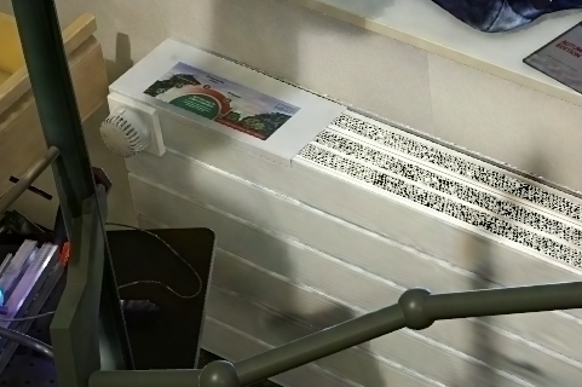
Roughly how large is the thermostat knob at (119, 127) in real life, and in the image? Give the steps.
Actual span ≈ 6.3 cm
Opposite edges: (108, 116), (142, 149)
Apparent span = √((142 − 108)² + (149 − 116)²) = 47 px
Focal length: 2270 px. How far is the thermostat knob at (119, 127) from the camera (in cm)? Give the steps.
Depth = focal length × actual span / apparent span = 2270 × 6.3 / 47 = 304.3 cm
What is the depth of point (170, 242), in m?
2.545
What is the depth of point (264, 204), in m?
2.936
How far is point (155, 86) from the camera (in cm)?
298.6
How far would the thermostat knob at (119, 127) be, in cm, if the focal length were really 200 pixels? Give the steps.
Depth = focal length × actual span / apparent span = 200 × 6.3 / 47 = 26.8 cm
